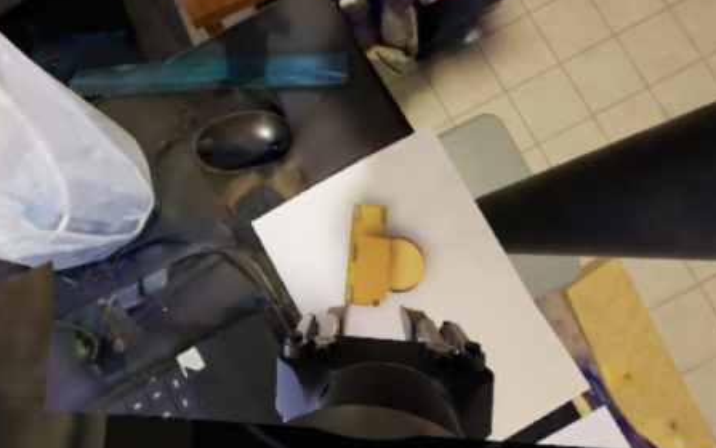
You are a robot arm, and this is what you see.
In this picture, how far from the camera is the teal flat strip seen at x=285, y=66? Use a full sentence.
From the viewpoint of this photo, the teal flat strip seen at x=285, y=66 is 29.0 centimetres away.
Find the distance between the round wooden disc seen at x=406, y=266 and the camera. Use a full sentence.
Measured from the camera, the round wooden disc seen at x=406, y=266 is 26.9 centimetres away.
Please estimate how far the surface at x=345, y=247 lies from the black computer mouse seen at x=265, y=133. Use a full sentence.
The direct distance between the surface at x=345, y=247 and the black computer mouse seen at x=265, y=133 works out to 13.8 centimetres.
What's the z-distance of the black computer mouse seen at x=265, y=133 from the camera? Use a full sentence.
From the look of it, the black computer mouse seen at x=265, y=133 is 25.9 centimetres from the camera.
